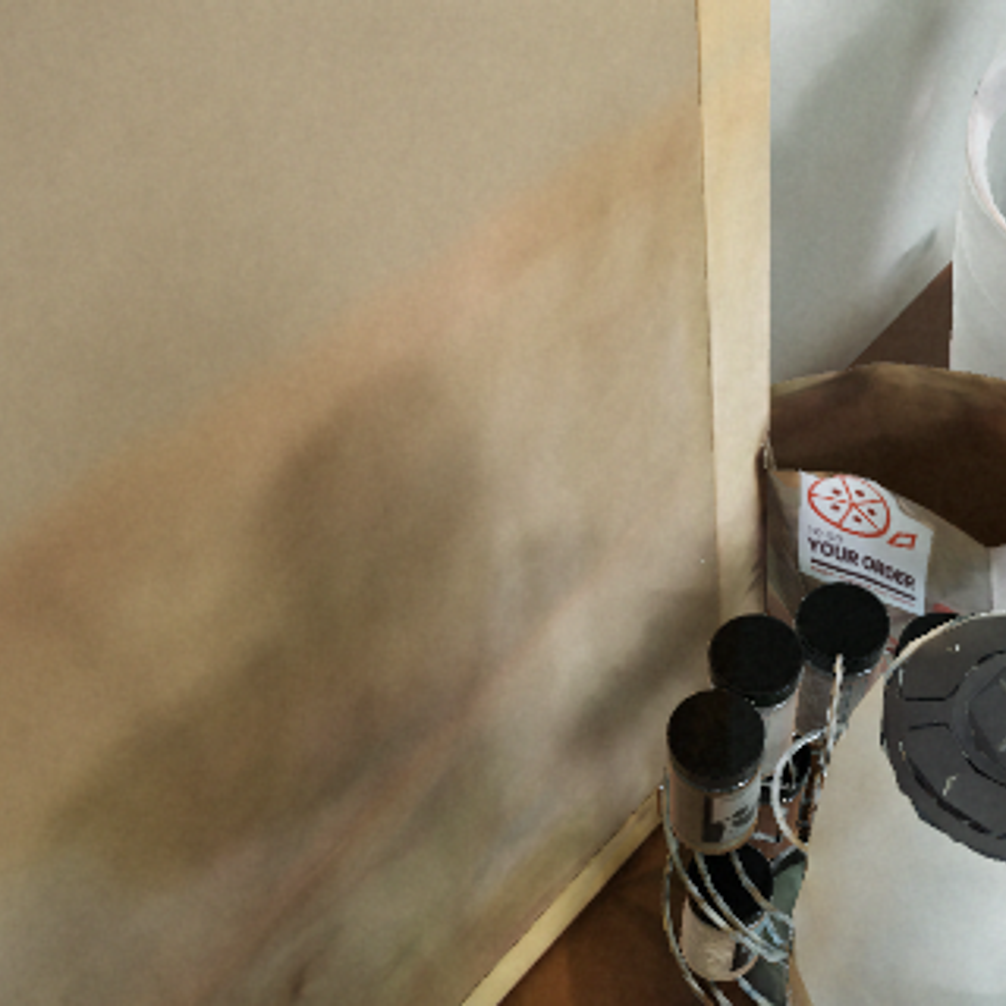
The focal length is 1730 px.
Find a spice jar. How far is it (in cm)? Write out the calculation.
Pixel: (721, 765)
Endpoints: (670, 771), (760, 771)
Size in the image = 760 − 670 = 90 px
Actual size ≈ 4.1 cm
Distance from the camera = focal length × actual size / size in the image = 1730 × 4.1 / 90 = 78.8 cm
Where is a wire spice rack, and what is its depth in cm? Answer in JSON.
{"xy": [787, 875], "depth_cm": 98.1}
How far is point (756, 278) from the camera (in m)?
0.750
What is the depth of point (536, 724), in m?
0.804
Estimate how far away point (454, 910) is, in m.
0.836
